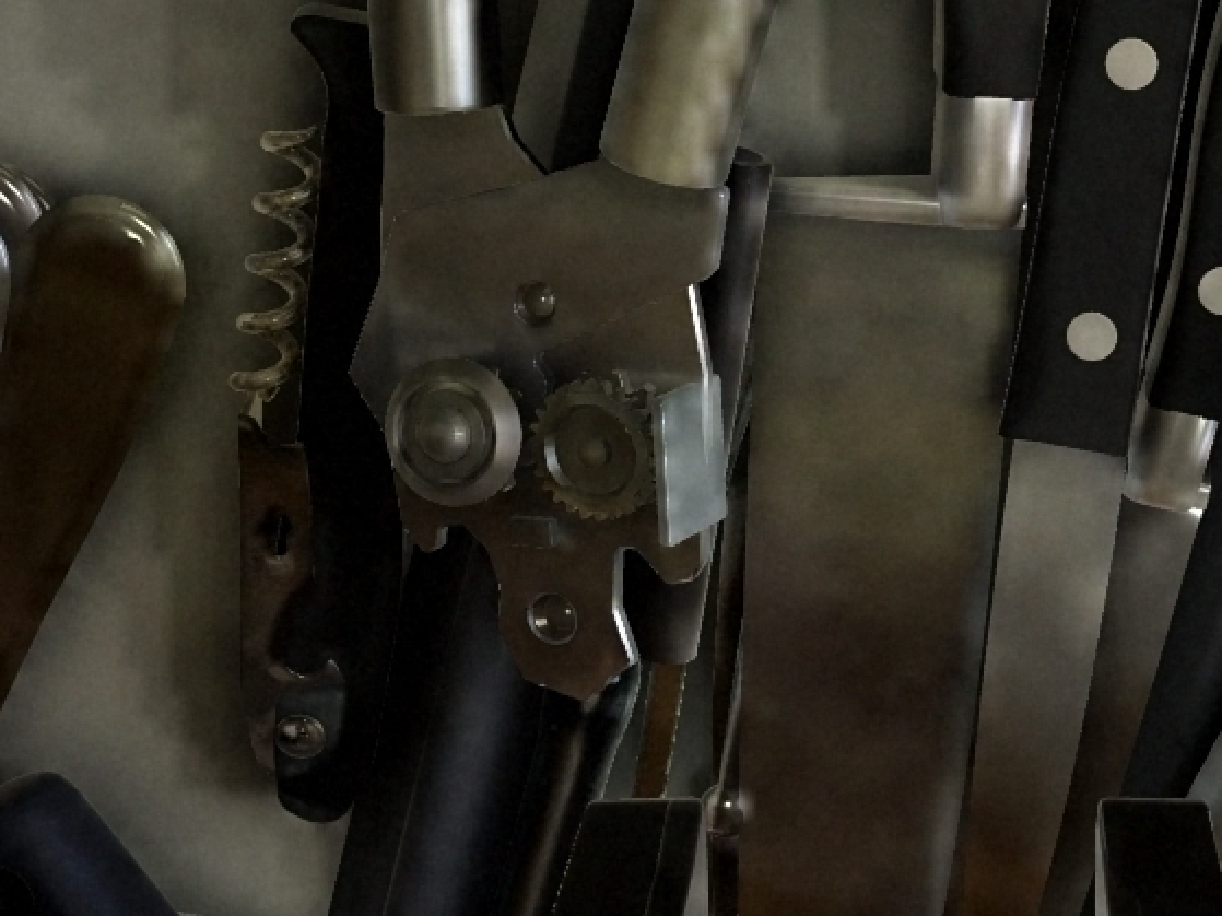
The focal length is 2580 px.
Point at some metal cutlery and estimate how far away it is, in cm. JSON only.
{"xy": [86, 285], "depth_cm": 37.0}
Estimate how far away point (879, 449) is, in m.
0.37
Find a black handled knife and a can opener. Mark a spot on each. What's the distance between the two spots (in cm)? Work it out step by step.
Black handled knife: pixel (1072, 331), depth ≈ 35.8 cm
Can opener: pixel (562, 311), depth ≈ 33.9 cm
Offset across the image ≈ 6.8 cm
Depth offset = 35.8 − 33.9 = 1.9 cm
Total distance = √(offset across the image² + depth offset²) = √(6.8² + 1.9²) = 7.1 cm
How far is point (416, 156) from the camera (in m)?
0.34
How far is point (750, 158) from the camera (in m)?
0.36
